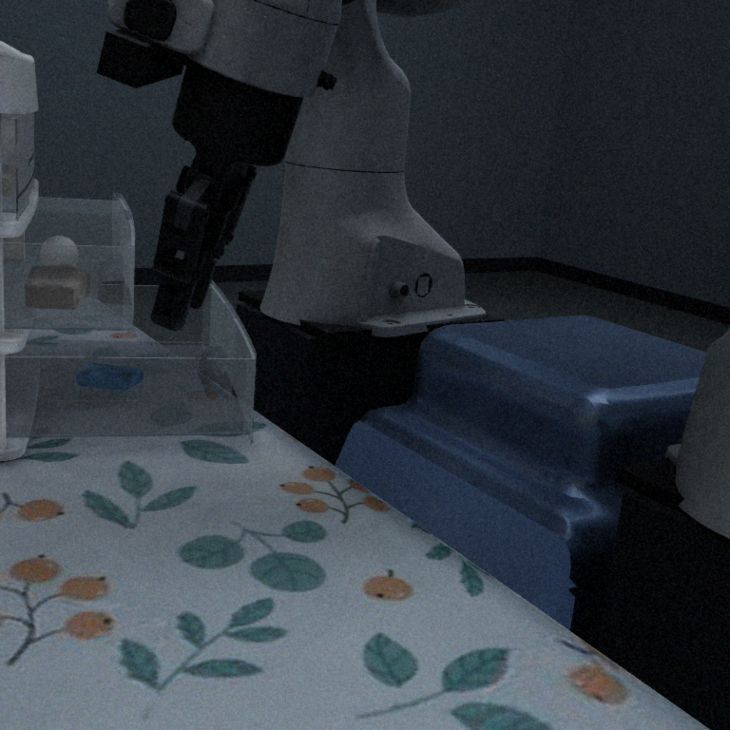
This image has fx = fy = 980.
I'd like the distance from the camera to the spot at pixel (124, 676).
351 mm from the camera.

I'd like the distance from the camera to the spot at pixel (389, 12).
887 mm from the camera.

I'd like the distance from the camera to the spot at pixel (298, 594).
415 mm from the camera.

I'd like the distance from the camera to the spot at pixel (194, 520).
477 mm from the camera.

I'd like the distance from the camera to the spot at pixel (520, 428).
708 mm from the camera.

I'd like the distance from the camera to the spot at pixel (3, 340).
510 mm from the camera.

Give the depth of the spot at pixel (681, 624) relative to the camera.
Maybe 538 mm.

